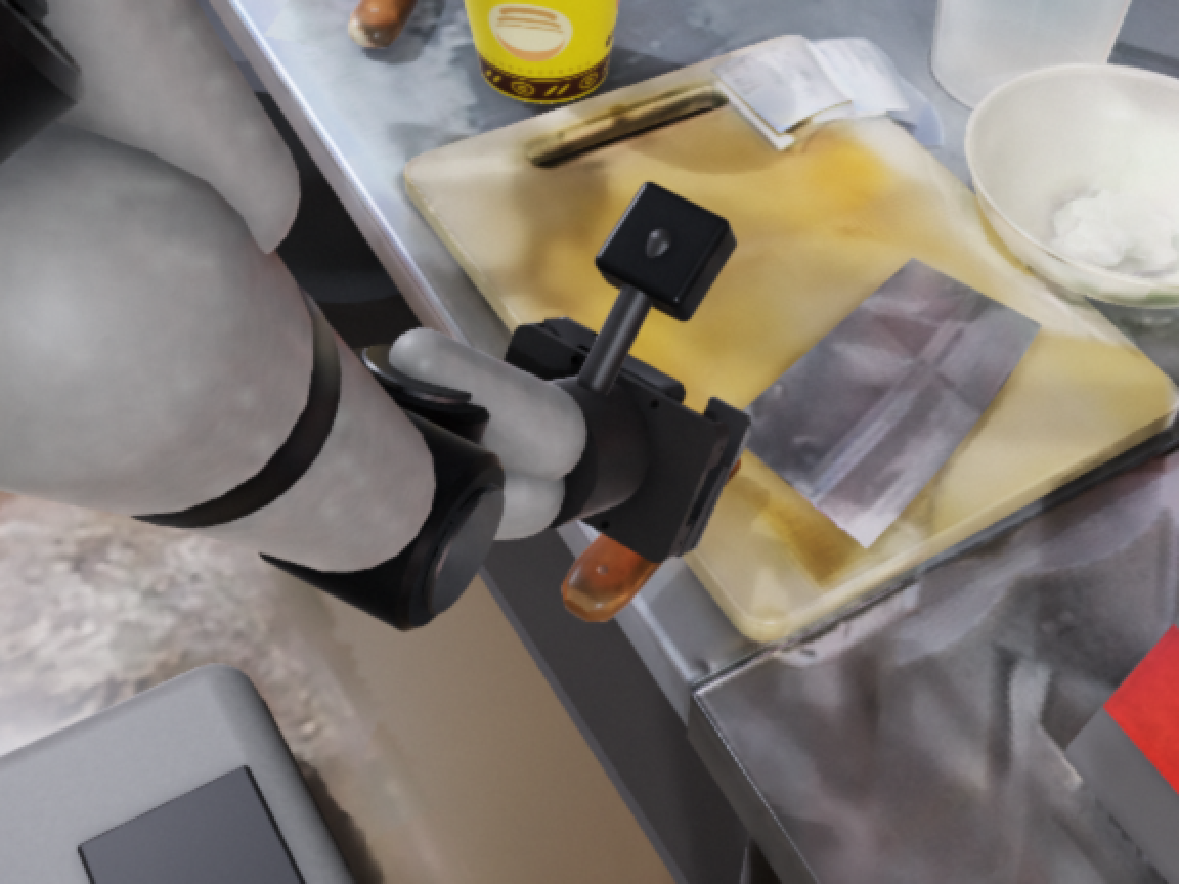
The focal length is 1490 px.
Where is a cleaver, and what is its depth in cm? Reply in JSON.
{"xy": [852, 467], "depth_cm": 76.4}
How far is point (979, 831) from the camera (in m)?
0.665
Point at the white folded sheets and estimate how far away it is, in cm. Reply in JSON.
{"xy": [768, 84], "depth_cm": 96.6}
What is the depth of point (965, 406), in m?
0.801
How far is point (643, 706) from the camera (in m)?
1.386
